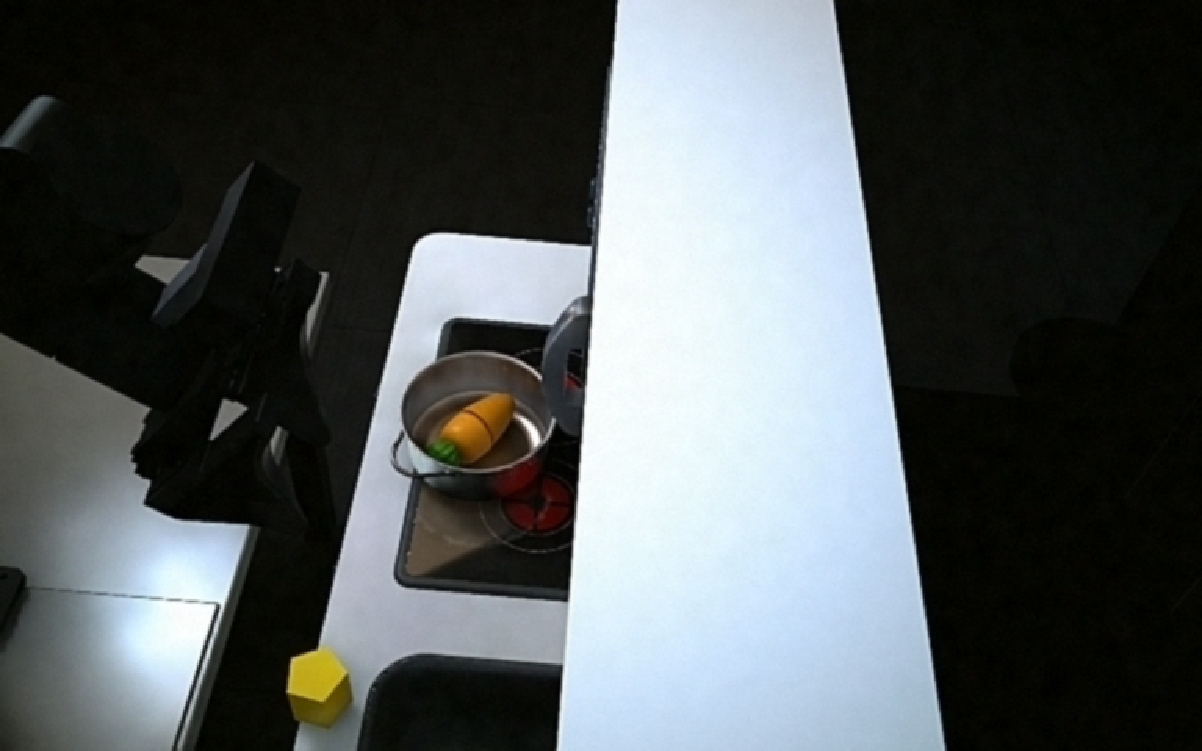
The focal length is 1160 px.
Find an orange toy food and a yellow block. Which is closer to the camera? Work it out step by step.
Orange toy food: at (500, 406), depth ≈ 93.5 cm
Yellow block: at (316, 675), depth ≈ 76.7 cm
Comparison: 76.7 < 93.5
Answer: yellow block
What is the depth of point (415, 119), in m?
2.14
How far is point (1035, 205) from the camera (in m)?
2.11
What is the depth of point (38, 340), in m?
0.53
